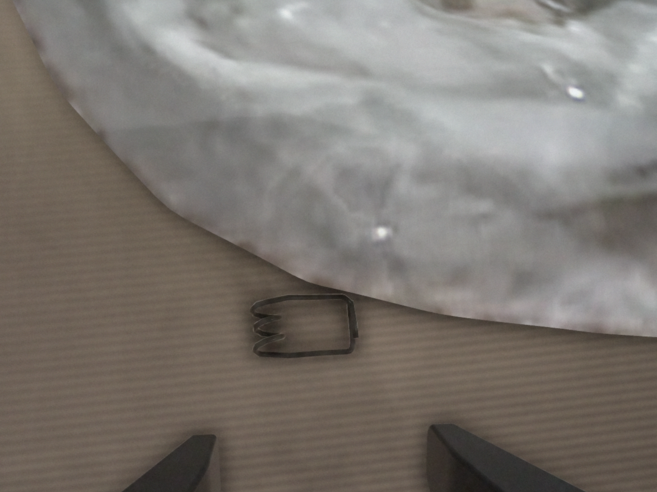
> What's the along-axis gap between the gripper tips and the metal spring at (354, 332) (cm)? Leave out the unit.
2.4
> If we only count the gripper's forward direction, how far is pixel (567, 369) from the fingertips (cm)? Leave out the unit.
2.3
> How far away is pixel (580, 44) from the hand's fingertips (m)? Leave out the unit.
0.095
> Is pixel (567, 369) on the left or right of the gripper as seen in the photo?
right
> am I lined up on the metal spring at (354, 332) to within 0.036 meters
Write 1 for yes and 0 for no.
1
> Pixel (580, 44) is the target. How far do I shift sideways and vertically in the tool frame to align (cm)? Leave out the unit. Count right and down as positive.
(5.4, -7.0)
